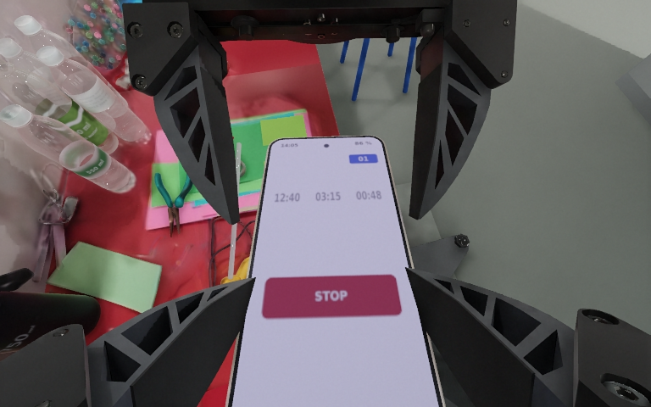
With respect to the gripper, is the long white stick at (230, 275) located on the left or on the right? -> left
How far forward is the long white stick at (230, 275), measured from the fingertips along where the gripper points in cm? Number only. -> 27.6
